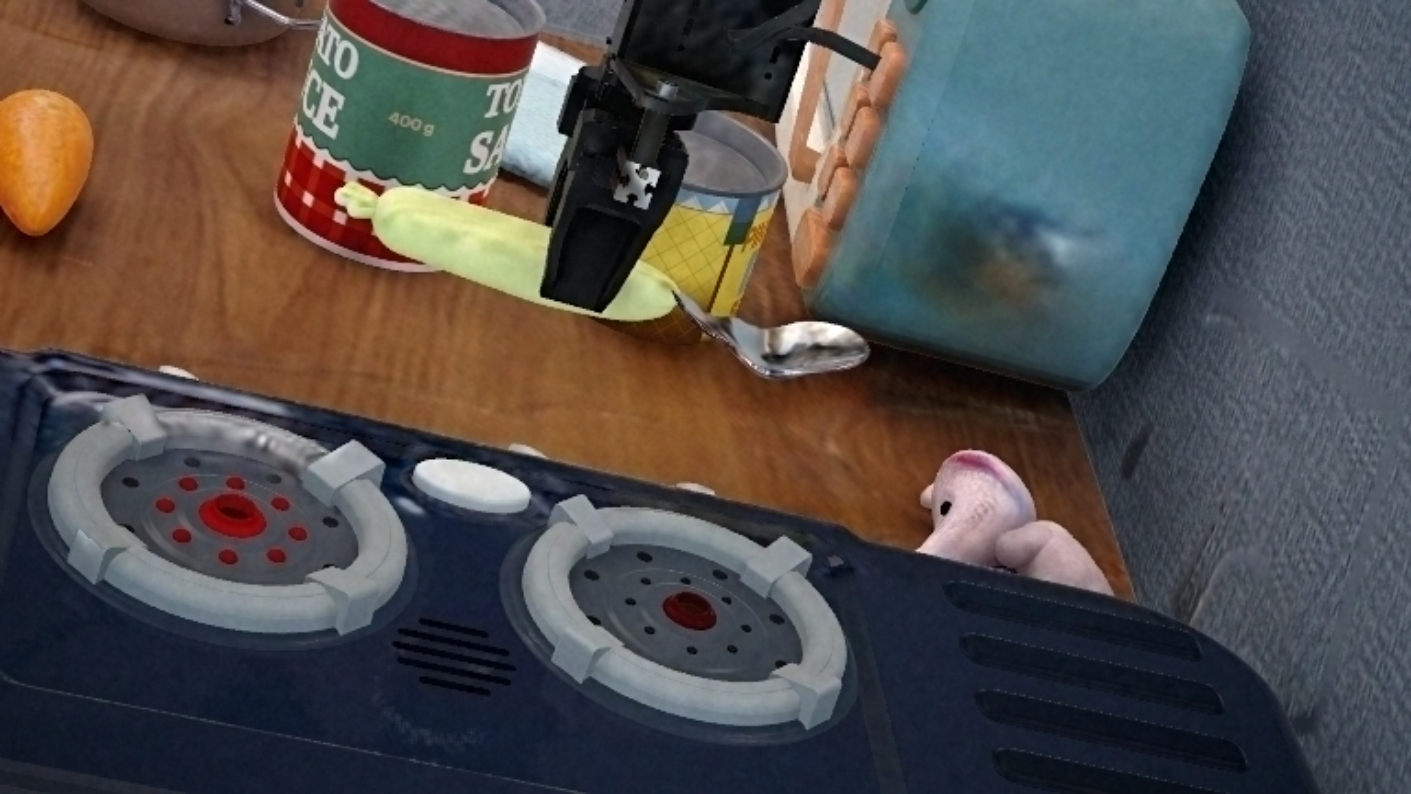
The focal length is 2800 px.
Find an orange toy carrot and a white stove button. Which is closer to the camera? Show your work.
Orange toy carrot: at (39, 135), depth: about 81.7 cm
White stove button: at (447, 476), depth: about 69.5 cm
Compare the depths: 69.5 < 81.7
Closer: white stove button
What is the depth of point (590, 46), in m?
1.084
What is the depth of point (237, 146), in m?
0.915
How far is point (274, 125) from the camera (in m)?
0.937
